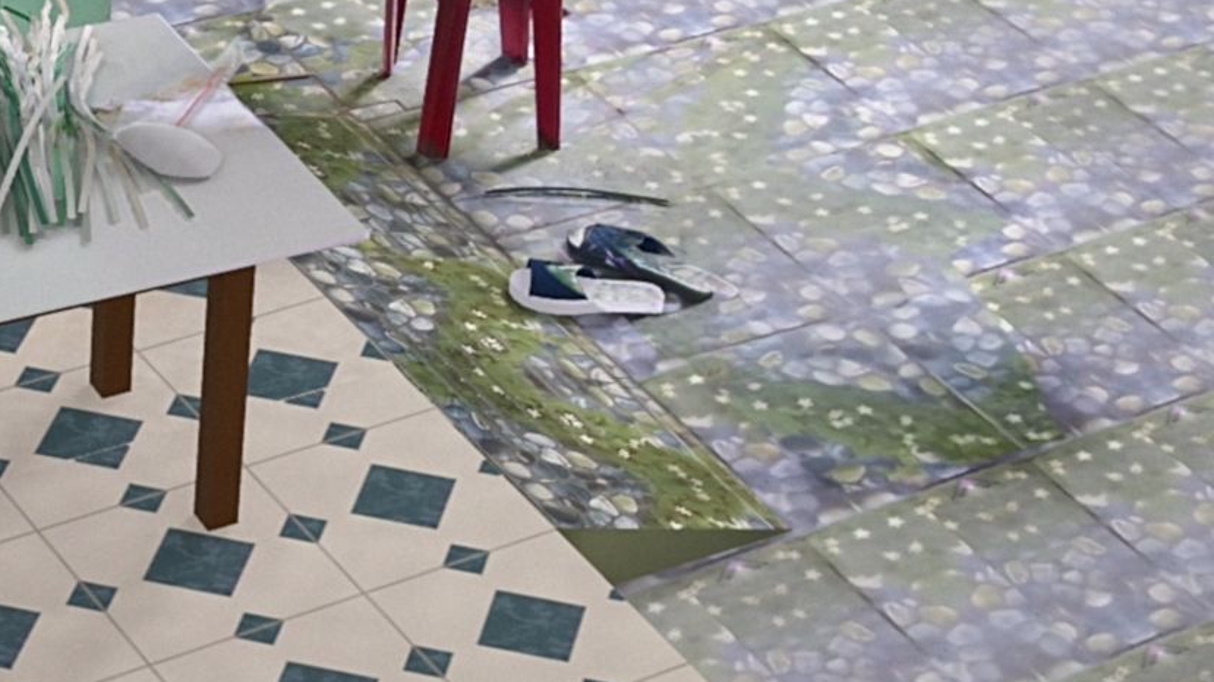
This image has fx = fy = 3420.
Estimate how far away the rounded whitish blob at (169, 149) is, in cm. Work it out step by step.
Real size ≈ 13.5 cm
Endpoints: (115, 141), (220, 158)
Apparent size = √((220 − 115)² + (158 − 141)²) = 106 px
Depth = focal length × real size ÷ apparent size = 3420 × 13.5 ÷ 106 = 435.6 cm
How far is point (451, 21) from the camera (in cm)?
547.6
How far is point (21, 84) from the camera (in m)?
4.468
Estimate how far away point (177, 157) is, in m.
4.319
